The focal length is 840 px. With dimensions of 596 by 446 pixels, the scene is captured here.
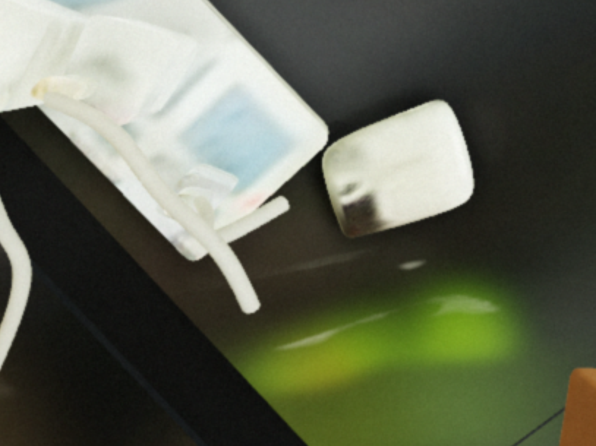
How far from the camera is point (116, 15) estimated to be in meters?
0.315

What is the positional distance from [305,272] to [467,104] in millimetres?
94

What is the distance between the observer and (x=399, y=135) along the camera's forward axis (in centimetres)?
32.7

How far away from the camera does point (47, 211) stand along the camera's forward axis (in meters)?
0.371

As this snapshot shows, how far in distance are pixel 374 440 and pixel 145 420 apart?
0.340ft

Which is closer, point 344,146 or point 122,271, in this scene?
point 344,146

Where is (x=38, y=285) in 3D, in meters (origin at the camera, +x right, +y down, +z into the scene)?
(-0.117, 0.028, 0.370)

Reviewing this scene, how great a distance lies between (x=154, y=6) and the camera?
0.314 meters

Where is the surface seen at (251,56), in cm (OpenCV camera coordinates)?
(-1.8, -6.2, 31.6)

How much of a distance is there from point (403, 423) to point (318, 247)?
0.087 metres

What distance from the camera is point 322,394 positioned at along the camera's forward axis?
372 millimetres

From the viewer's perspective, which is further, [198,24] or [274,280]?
[274,280]

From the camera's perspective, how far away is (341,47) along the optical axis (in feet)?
1.124

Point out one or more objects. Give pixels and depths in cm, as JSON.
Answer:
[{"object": "white rounded gadget", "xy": [397, 161], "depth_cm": 32.8}]

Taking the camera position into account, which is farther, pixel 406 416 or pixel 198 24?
pixel 406 416

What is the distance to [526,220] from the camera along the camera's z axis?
0.353 metres

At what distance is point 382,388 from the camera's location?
370 mm

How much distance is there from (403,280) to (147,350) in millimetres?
120
